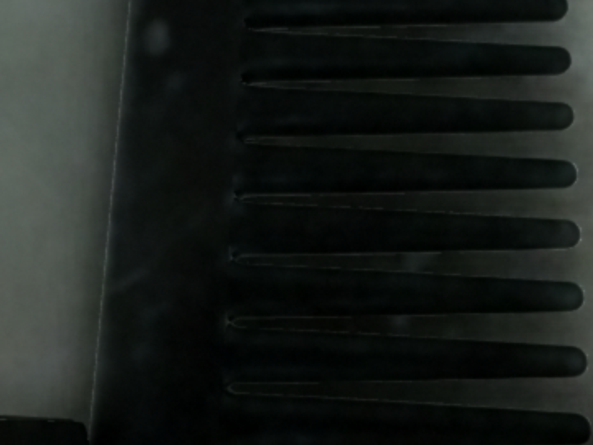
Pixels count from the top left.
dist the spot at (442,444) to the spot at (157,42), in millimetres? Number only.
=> 64
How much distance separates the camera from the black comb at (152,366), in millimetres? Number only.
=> 89
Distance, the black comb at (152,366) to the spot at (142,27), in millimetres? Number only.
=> 45
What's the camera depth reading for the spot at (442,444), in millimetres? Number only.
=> 86
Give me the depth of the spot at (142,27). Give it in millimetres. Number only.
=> 98
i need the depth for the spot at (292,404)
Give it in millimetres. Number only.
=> 88
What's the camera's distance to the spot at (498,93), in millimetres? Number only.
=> 111
